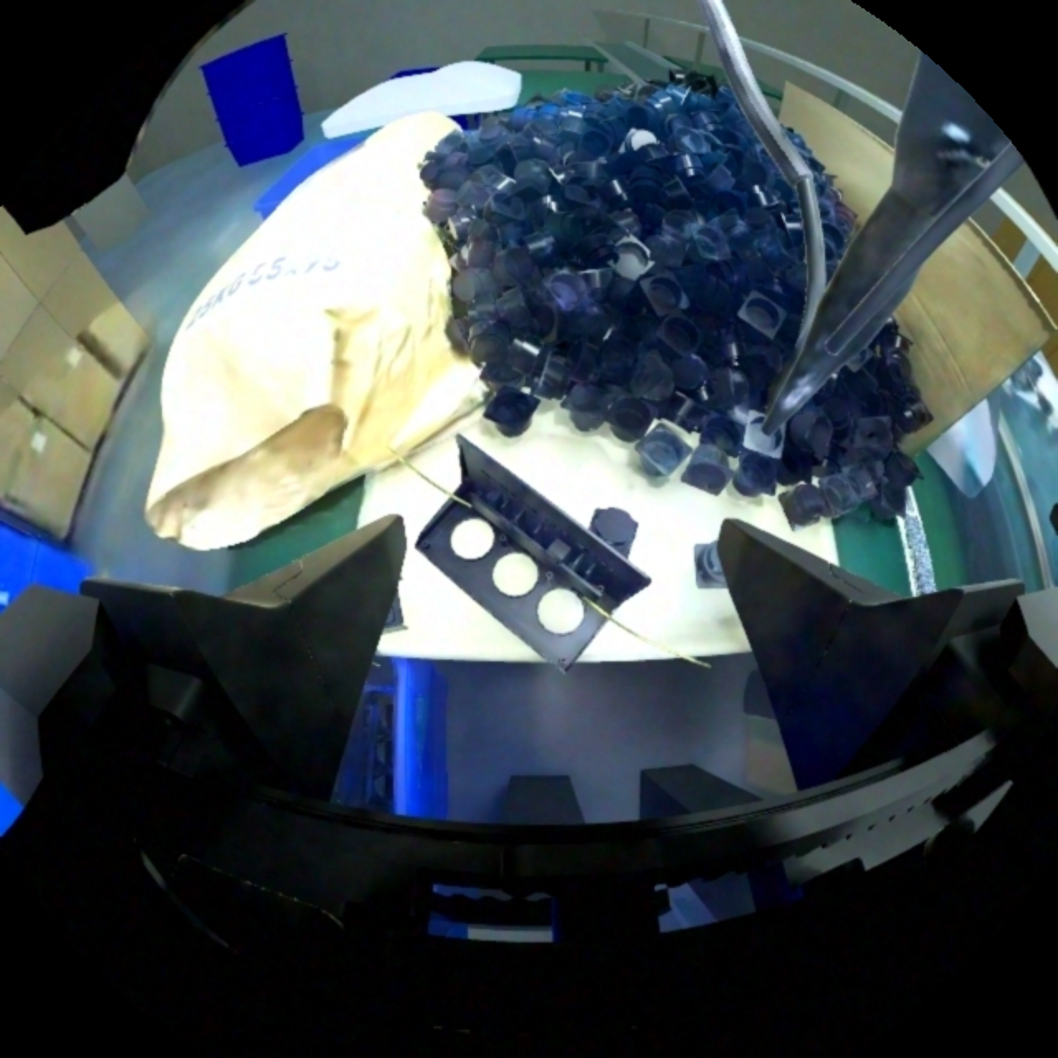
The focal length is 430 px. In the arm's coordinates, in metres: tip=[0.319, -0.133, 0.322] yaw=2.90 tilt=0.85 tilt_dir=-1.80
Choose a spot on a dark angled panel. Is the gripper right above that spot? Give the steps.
Dark angled panel: at (552, 549)
Where the gripper would land: (545, 632)
Gap right in the image ≈ 0.004 m
Gap up in the image ≈ 0.061 m
Image right, in the arm's axes = (cos(yaw), sin(yaw)) = (cos(2.90), sin(2.90)) = (-0.971, 0.239)
Image up, in the arm's axes = (-sin(yaw), cos(yaw)) = (-0.239, -0.971)
Move = gap right × image right + gap up × image up = 0.004 × (-0.971, 0.239) + 0.061 × (-0.239, -0.971) = (-0.018, -0.058) m
Goal = tip + move = (0.319, -0.133) + (-0.018, -0.058) = (0.301, -0.191) m
Length of the move = √((-0.018)² + (-0.058)²) = 0.061 m
Lined up (within 0.02 m)? 0.061 ≥ 0.02, so no
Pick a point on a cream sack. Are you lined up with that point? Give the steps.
Cream sack: at (376, 326)
Where the gripper would land: (545, 632)
Gap right in the image ≈ -0.138 m
Gap up in the image ≈ 0.214 m
Image right, in the arm's axes = (cos(yaw), sin(yaw)) = (cos(2.90), sin(2.90)) = (-0.971, 0.239)
Image up, in the arm's axes = (-sin(yaw), cos(yaw)) = (-0.239, -0.971)
Move = gap right × image right + gap up × image up = -0.138 × (-0.971, 0.239) + 0.214 × (-0.239, -0.971) = (0.083, -0.241) m
Goal = tip + move = (0.319, -0.133) + (0.083, -0.241) = (0.402, -0.374) m
Length of the move = √(0.083² + (-0.241)²) = 0.255 m
Lined up (within 0.02 m)? 0.255 ≥ 0.02, so no
